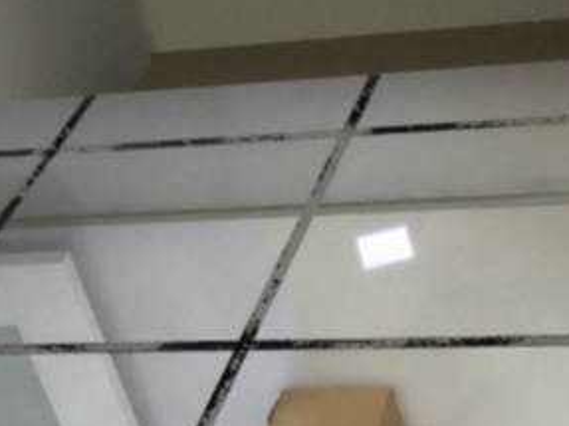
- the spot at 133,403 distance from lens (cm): 400
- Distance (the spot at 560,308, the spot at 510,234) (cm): 20
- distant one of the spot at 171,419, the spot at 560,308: spot at 171,419
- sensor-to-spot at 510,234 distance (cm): 340
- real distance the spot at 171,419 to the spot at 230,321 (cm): 37
